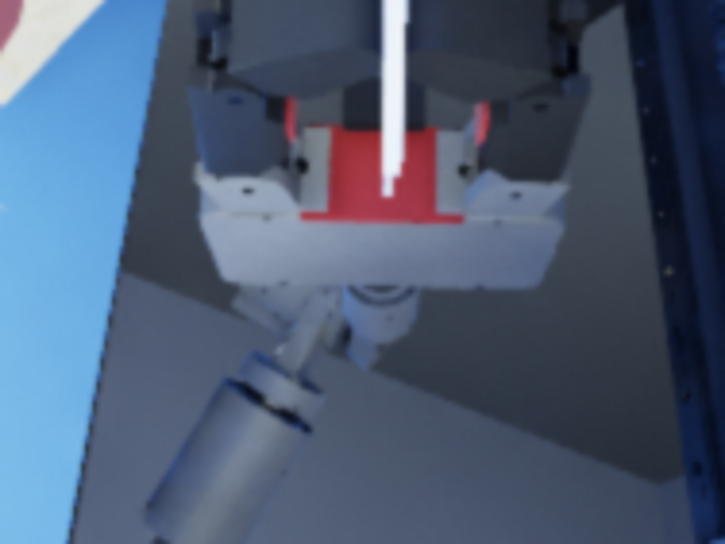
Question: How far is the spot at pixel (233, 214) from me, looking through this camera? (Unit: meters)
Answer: 0.569m

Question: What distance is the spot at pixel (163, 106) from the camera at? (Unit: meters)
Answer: 1.896m

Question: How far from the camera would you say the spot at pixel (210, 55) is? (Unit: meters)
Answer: 0.470m

